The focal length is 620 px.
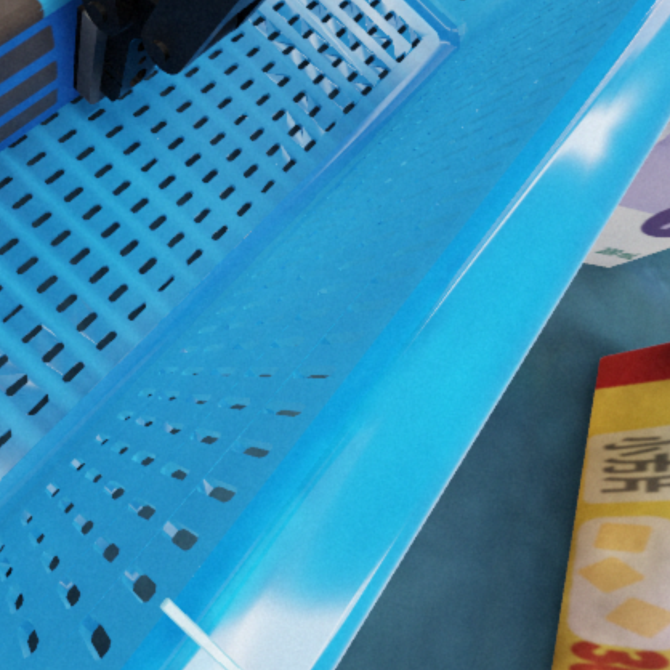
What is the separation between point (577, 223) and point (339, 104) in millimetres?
137

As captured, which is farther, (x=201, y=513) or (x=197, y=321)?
(x=197, y=321)

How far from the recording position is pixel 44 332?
0.516 ft

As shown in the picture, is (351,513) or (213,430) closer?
(351,513)

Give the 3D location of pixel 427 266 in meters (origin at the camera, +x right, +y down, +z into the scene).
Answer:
(0.014, -0.011, 0.098)

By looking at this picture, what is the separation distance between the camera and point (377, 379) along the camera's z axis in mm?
82

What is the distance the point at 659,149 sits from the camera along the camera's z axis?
0.564ft

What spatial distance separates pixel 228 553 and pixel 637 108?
0.103 m

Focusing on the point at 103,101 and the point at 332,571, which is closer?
the point at 332,571

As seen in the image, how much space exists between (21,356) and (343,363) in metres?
0.103

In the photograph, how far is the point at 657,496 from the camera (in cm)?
19.8

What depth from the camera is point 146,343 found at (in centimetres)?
16.8

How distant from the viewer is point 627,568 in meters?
0.197

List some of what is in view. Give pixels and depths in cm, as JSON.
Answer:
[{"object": "blue basket", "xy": [449, 221], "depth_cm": 11.0}]

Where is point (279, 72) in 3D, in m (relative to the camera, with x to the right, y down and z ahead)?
(-0.020, -0.092, 0.209)

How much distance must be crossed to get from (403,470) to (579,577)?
0.512 feet

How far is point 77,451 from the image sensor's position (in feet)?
0.486

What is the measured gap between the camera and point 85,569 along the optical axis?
9.3cm
